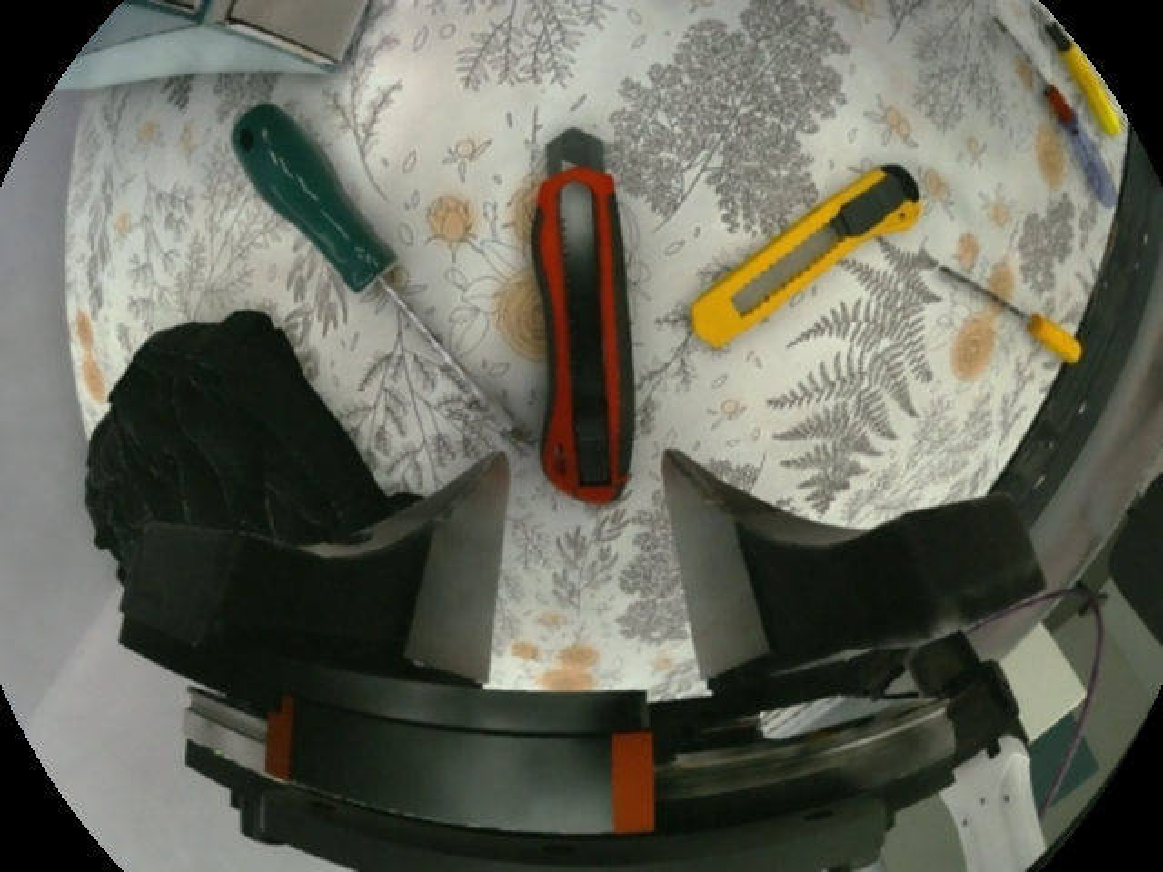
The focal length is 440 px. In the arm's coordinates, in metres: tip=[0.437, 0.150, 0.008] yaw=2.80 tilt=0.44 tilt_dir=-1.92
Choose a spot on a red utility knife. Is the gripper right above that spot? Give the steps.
Red utility knife: at (604, 418)
Where the gripper would land: (583, 391)
Error right in the image ≈ 0.008 m
Error up in the image ≈ -0.012 m
Image right, in the arm's axes = (cos(yaw), sin(yaw)) = (cos(2.80), sin(2.80)) = (-0.942, 0.335)
Image up, in the arm's axes = (-sin(yaw), cos(yaw)) = (-0.335, -0.942)
Move = error right * image right + error up * image up = 0.008 * (-0.942, 0.335) + (-0.012) * (-0.335, -0.942) = (-0.004, 0.014) m
Goal = tip + move = (0.437, 0.150) + (-0.004, 0.014) = (0.433, 0.164) m
Length of the move = sqrt((-0.004)^2 + 0.014^2) = 0.015 m
Lined up (within 0.02 m)? 0.015 < 0.02, so yes
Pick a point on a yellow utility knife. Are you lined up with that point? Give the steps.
Yellow utility knife: at (845, 220)
Where the gripper would land: (583, 391)
Error right in the image ≈ 0.111 m
Error up in the image ≈ 0.073 m
Image right, in the arm's axes = (cos(yaw), sin(yaw)) = (cos(2.80), sin(2.80)) = (-0.942, 0.335)
Image up, in the arm's axes = (-sin(yaw), cos(yaw)) = (-0.335, -0.942)
Move = error right * image right + error up * image up = 0.111 * (-0.942, 0.335) + 0.073 * (-0.335, -0.942) = (-0.129, -0.032) m
Goal = tip + move = (0.437, 0.150) + (-0.129, -0.032) = (0.308, 0.118) m
Length of the move = sqrt((-0.129)^2 + (-0.032)^2) = 0.133 m
Lined up (within 0.02 m)? 0.133 >= 0.02, so no
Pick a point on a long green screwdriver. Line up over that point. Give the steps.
Long green screwdriver: at (308, 198)
Where the gripper would land: (583, 391)
Error right in the image ≈ -0.097 m
Error up in the image ≈ 0.095 m
Image right, in the arm's axes = (cos(yaw), sin(yaw)) = (cos(2.80), sin(2.80)) = (-0.942, 0.335)
Image up, in the arm's axes = (-sin(yaw), cos(yaw)) = (-0.335, -0.942)
Move = error right * image right + error up * image up = -0.097 * (-0.942, 0.335) + 0.095 * (-0.335, -0.942) = (0.060, -0.122) m
Goal = tip + move = (0.437, 0.150) + (0.060, -0.122) = (0.497, 0.028) m
Length of the move = sqrt(0.060^2 + (-0.122)^2) = 0.136 m
Lined up before the move (within 0.02 m)? 0.136 >= 0.02, so no
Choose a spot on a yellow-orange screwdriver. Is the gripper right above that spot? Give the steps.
Yellow-orange screwdriver: at (1045, 329)
Where the gripper would land: (583, 391)
Error right in the image ≈ 0.280 m
Error up in the image ≈ 0.039 m
Image right, in the arm's axes = (cos(yaw), sin(yaw)) = (cos(2.80), sin(2.80)) = (-0.942, 0.335)
Image up, in the arm's axes = (-sin(yaw), cos(yaw)) = (-0.335, -0.942)
Move = error right * image right + error up * image up = 0.280 * (-0.942, 0.335) + 0.039 * (-0.335, -0.942) = (-0.277, 0.057) m
Goal = tip + move = (0.437, 0.150) + (-0.277, 0.057) = (0.160, 0.207) m
Length of the move = sqrt((-0.277)^2 + 0.057^2) = 0.283 m
Lined up (within 0.02 m)? 0.283 >= 0.02, so no
